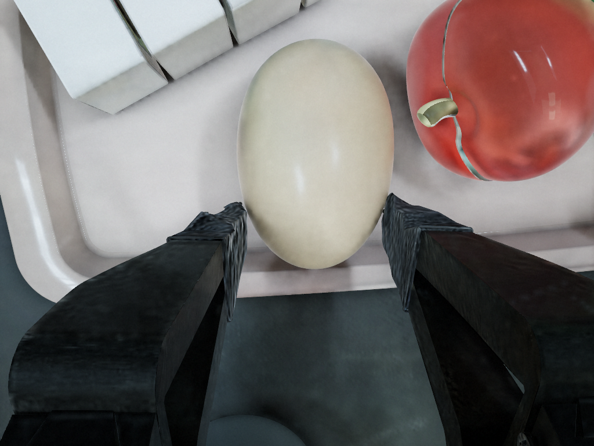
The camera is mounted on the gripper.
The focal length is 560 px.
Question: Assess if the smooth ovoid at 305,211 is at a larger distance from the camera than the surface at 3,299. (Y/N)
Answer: N

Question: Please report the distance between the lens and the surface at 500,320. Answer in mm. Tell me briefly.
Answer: In this image, the depth of the surface at 500,320 is roughly 86 millimeters.

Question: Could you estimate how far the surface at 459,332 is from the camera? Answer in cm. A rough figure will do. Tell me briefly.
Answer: The distance from the camera to the surface at 459,332 is 12 centimeters.

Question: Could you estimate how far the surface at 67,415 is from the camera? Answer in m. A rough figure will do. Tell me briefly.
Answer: Measured from the camera, the surface at 67,415 is 0.07 meters away.

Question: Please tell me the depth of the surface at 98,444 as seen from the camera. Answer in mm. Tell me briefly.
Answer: The camera sees the surface at 98,444 at a depth of 71 millimeters.

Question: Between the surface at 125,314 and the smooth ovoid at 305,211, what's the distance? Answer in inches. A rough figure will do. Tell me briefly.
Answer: Between the surface at 125,314 and the smooth ovoid at 305,211, the distance is 2 inches.

